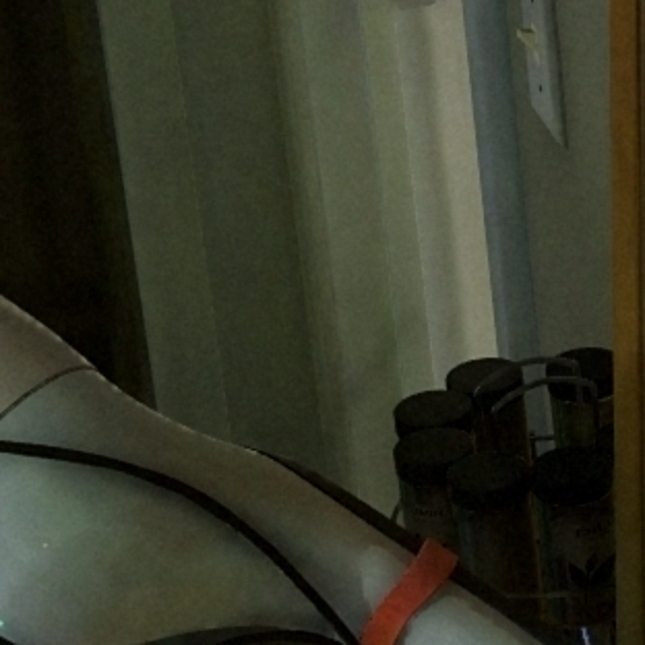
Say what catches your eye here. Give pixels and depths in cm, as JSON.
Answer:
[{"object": "spice rack", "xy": [495, 431], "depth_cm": 190.5}]

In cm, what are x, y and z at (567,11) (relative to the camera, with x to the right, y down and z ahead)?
(14.6, -18.5, 207.6)

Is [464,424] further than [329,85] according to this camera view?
No

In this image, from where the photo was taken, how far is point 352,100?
3.119 metres

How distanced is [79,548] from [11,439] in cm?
5.2

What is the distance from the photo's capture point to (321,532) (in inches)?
56.37

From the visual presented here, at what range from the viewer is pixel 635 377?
5.561 feet

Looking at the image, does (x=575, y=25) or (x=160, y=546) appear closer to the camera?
(x=160, y=546)

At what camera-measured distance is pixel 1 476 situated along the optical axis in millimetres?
1385

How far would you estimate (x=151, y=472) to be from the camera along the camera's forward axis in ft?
4.563

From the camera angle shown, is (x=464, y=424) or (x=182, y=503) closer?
(x=182, y=503)

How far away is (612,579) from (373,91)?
4.206 feet

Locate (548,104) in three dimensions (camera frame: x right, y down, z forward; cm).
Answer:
(14.0, -13.5, 215.2)

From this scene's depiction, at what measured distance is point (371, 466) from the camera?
3.284 metres

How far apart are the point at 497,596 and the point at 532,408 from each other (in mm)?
942

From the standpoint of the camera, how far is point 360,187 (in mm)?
3157

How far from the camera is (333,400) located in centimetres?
325.2

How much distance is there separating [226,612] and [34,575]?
97mm
